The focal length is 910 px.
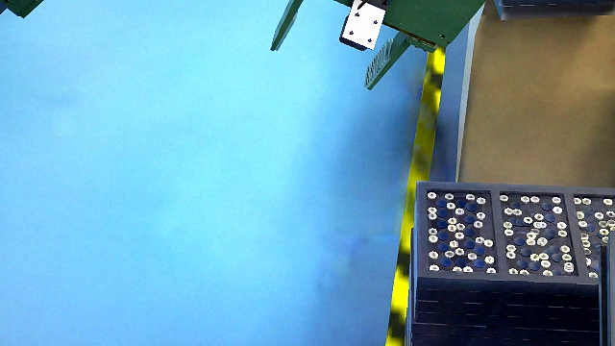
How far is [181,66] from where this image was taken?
2486mm

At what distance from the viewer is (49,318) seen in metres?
1.849

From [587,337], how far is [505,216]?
222 mm

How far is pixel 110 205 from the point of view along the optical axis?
6.857 feet

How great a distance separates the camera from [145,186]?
2.133m

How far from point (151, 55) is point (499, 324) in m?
1.457

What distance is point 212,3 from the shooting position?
2.723m

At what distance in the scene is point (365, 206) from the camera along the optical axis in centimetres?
206.7

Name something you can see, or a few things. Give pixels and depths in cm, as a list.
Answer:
- dark blue container (557, 12): 154.8 cm

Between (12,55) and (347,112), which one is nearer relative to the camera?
(347,112)

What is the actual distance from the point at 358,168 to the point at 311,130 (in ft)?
0.603

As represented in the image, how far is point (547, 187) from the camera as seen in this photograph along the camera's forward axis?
58.05 inches

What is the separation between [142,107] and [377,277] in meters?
0.825

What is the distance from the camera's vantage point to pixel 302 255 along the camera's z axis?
1.961 meters

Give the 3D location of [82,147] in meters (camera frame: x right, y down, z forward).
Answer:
(-0.555, -0.063, 2.244)

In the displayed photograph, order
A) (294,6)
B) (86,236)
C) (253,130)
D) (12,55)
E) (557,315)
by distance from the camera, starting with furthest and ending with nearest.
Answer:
(12,55) > (253,130) > (86,236) > (557,315) > (294,6)

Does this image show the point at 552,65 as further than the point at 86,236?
No

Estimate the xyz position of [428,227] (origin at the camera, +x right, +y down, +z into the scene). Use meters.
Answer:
(0.189, 0.085, 1.427)
